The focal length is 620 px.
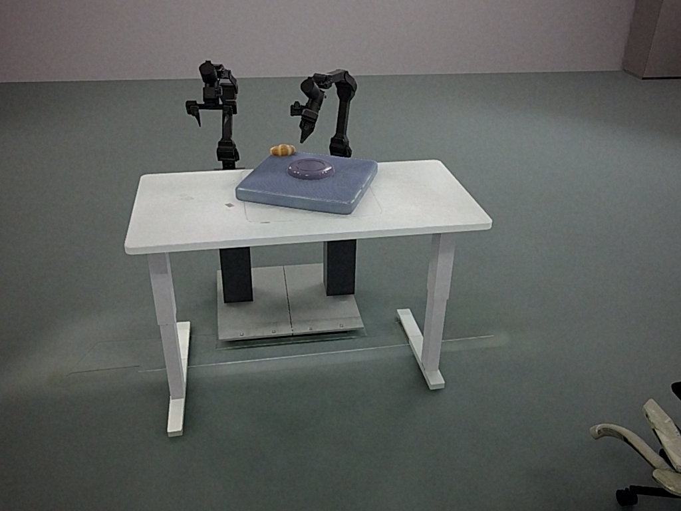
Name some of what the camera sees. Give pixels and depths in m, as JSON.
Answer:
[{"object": "plate", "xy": [310, 166], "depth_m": 2.326}, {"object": "blue cushion", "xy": [272, 177], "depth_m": 2.282}, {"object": "office chair", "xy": [659, 426], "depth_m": 1.739}]

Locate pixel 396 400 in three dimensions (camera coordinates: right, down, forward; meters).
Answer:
(0.226, 0.583, 2.505)

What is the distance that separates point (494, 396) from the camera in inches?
99.81

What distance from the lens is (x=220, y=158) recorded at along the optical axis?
2712mm

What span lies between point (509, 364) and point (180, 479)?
1.44m

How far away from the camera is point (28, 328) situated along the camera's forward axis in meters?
2.88

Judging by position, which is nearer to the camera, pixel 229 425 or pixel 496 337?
pixel 229 425

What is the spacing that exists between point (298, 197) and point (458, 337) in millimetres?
1151

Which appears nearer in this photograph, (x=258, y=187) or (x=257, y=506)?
(x=257, y=506)

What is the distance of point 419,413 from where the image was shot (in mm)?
2442

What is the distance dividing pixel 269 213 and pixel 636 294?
2.10 meters

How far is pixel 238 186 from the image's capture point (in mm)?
2228

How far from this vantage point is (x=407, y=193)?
2.32 m

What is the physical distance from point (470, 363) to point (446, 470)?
62.1 cm

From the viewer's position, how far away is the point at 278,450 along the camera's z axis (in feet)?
7.43

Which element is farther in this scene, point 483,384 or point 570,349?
point 570,349

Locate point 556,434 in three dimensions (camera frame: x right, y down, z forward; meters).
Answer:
(0.818, 0.679, 2.356)

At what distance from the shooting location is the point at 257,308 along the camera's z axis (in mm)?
2971
